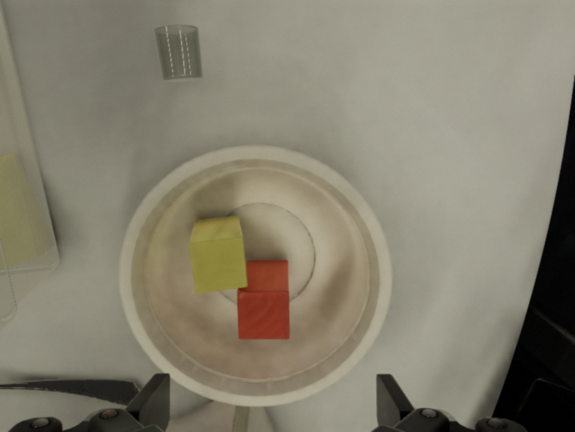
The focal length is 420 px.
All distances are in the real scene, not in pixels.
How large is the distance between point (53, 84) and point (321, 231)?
0.655 ft

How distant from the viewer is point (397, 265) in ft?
0.986

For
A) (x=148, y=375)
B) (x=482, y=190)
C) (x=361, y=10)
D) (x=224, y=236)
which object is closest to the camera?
(x=224, y=236)

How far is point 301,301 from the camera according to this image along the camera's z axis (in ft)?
0.968

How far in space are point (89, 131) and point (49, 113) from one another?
2.7 centimetres

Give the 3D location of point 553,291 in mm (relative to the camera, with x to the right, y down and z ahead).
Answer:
(695, 197, 1104)

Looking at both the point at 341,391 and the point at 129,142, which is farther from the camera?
the point at 341,391

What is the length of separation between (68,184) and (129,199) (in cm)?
4.2

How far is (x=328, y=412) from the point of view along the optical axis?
0.323 metres

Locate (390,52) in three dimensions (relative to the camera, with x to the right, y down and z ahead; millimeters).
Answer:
(66, -105, 273)

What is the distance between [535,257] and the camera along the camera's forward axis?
301 mm

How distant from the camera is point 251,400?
0.826ft

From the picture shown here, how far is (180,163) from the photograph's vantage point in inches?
11.22

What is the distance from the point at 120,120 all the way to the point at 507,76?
0.256 m

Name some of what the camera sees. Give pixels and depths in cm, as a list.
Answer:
- red block (272, 291): 23.3 cm
- yellow block (221, 249): 22.6 cm
- clear cylinder (174, 64): 24.8 cm

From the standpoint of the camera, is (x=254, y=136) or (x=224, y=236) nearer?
(x=224, y=236)

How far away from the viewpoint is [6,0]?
0.264 metres

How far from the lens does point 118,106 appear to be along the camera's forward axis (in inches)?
10.92
